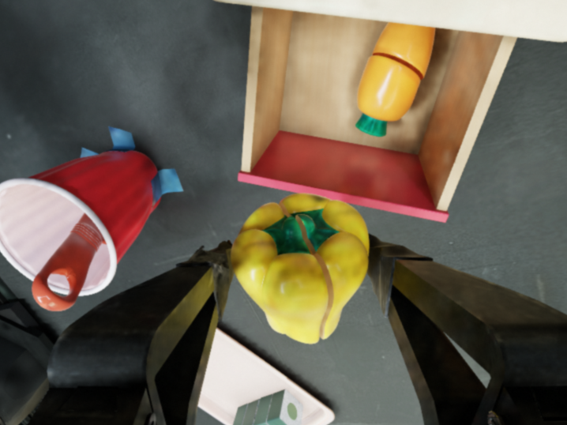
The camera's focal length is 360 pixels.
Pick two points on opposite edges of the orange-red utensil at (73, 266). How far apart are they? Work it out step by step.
True size ≈ 2.1 cm
Opposite edges: (54, 252), (86, 277)
Size in the image = √((86 − 54)² + (277 − 252)²) = 41 px
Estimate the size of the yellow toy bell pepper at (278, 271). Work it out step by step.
True size ≈ 5.9 cm
Opposite edges: (249, 216), (315, 342)
Size in the image = √((315 − 249)² + (342 − 216)²) = 142 px
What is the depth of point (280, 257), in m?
0.122
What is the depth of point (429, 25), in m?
0.143
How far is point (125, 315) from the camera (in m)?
0.081
